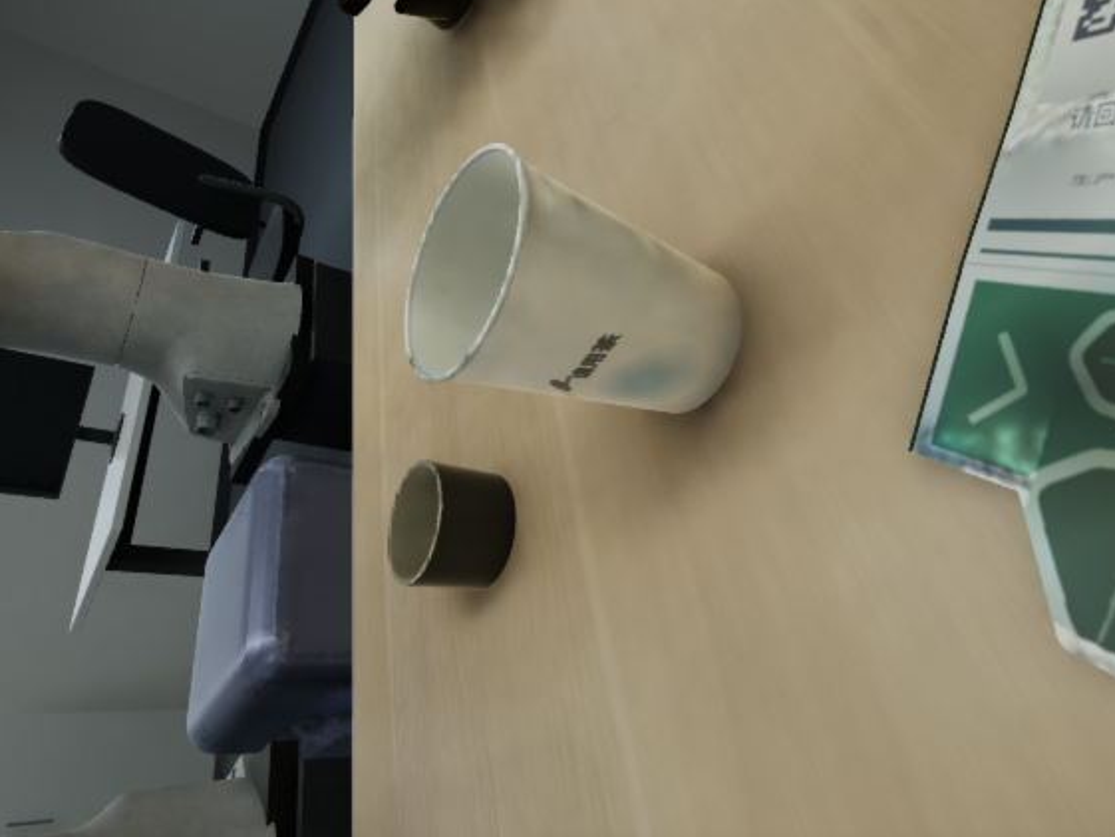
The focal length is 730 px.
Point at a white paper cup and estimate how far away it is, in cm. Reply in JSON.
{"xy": [589, 287], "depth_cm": 20.3}
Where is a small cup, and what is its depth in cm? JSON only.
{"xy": [438, 541], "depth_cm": 30.8}
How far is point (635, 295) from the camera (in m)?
0.21
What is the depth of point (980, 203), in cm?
18.4
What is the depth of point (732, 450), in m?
0.24
